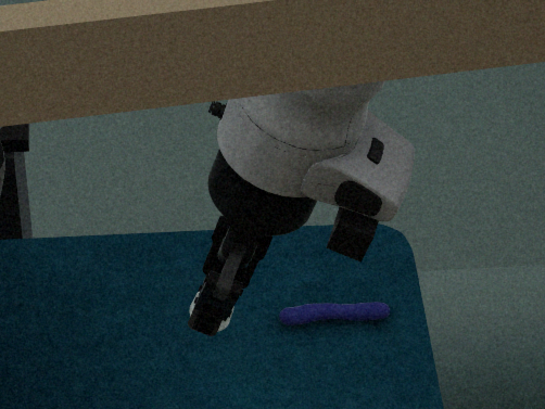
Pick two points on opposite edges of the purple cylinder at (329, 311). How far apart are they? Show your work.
Actual size ≈ 10.1 cm
Edge pixels: (279, 315), (389, 308)
Size in the image = √((389 − 279)² + (315 − 308)²) = 110 px
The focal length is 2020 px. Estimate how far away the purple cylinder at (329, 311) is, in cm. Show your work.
Depth = focal length × actual size ÷ size in the image = 2020 × 10.1 ÷ 110 = 185.5 cm
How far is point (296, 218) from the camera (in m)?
1.350
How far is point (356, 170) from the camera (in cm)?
130.4
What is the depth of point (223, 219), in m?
1.384
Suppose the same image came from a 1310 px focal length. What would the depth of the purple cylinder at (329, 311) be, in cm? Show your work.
Depth = focal length × actual size ÷ size in the image = 1310 × 10.1 ÷ 110 = 120.3 cm
